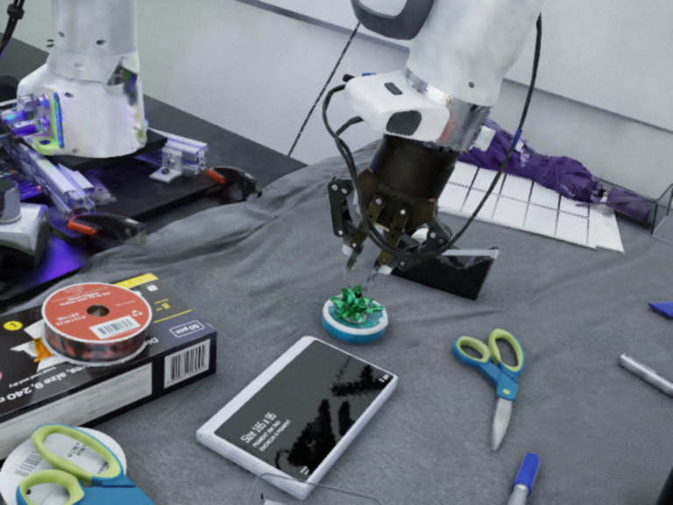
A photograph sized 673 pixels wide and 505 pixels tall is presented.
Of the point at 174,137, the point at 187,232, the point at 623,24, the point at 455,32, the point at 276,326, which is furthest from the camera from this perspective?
the point at 623,24

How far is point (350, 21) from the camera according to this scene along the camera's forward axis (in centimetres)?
162.9

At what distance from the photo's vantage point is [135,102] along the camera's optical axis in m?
1.06

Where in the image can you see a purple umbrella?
[522,160]

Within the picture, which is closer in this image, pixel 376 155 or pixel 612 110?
pixel 376 155

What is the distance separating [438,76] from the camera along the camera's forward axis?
2.074 ft

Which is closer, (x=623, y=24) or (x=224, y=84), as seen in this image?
(x=623, y=24)

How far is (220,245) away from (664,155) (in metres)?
0.83

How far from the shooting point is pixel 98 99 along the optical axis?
3.331 feet

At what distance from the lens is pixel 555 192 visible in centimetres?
132.2

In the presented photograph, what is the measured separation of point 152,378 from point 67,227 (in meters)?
0.34

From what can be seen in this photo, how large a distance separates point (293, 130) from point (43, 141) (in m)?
0.85

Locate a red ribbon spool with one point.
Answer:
(93, 338)

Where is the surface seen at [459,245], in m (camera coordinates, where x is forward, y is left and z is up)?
(1.107, -0.183, 0.010)

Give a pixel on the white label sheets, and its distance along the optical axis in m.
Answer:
[511,194], 1.288 m

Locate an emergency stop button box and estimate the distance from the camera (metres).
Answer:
[13,242], 0.875 metres

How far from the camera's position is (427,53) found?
640mm

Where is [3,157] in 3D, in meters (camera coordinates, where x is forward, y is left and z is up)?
(1.119, 0.500, 0.143)

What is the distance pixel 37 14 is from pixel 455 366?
197.0cm

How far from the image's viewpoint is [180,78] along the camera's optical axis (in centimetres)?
200.2

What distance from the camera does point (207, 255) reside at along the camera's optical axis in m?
0.98
